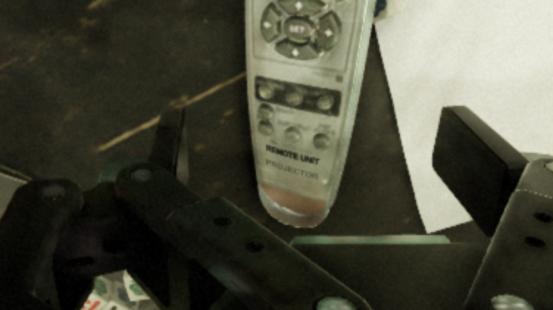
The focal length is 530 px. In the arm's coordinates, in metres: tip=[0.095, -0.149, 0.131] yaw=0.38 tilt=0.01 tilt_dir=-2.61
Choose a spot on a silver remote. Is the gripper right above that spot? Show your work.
Silver remote: pixel (321, 59)
Spot straight below the gripper: (293, 82)
Error right in the image: about 0.009 m
Error up in the image: about 0.011 m
Image right, in the arm's axes = (cos(yaw), sin(yaw)) = (cos(0.38), sin(0.38)) = (0.929, 0.371)
Image up, in the arm's axes = (-sin(yaw), cos(yaw)) = (-0.371, 0.929)
Move = error right * image right + error up * image up = 0.009 * (0.929, 0.371) + 0.011 * (-0.371, 0.929) = (0.004, 0.014) m
Target = tip + move = (0.095, -0.149) + (0.004, 0.014) = (0.099, -0.135) m
Distance to move = sqrt(0.004^2 + 0.014^2) = 0.015 m
Lined up (within 0.02 m)? 0.015 < 0.02, so yes
